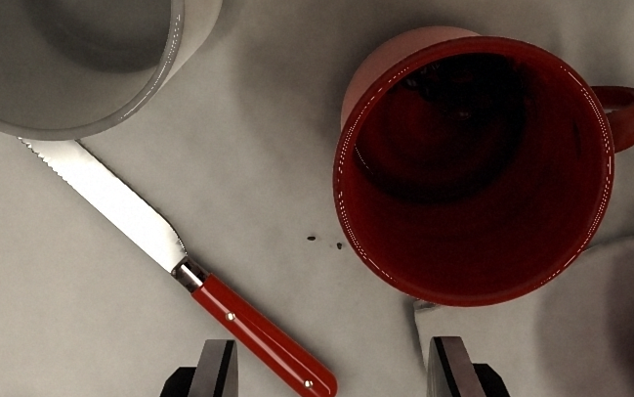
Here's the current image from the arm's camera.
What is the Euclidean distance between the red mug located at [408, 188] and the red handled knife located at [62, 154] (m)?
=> The distance is about 0.152 m.
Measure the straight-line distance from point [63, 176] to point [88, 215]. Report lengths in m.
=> About 0.022 m apart.
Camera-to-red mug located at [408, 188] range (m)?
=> I'd say 0.308 m.
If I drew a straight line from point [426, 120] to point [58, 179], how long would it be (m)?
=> About 0.164 m apart.
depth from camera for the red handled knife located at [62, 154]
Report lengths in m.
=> Depth: 0.299 m.
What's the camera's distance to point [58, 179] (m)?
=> About 0.307 m from the camera.
